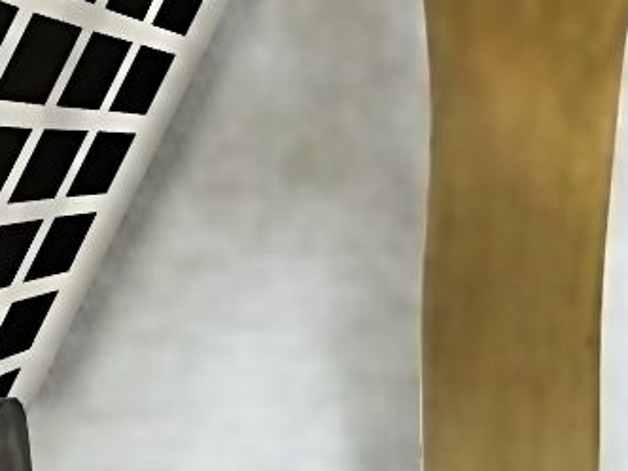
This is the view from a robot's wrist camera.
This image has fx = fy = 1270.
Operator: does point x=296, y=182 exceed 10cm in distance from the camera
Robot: yes
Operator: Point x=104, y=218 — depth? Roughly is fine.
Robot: 22cm
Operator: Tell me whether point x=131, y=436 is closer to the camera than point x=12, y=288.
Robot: no
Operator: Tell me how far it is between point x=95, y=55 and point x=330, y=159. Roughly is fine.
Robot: 4cm
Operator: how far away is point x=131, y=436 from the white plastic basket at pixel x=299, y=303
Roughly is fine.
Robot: 4cm
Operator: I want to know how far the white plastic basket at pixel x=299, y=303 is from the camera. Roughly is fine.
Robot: 22cm
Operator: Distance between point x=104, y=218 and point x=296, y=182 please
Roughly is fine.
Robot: 3cm
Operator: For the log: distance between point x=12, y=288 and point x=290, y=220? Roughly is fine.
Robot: 5cm
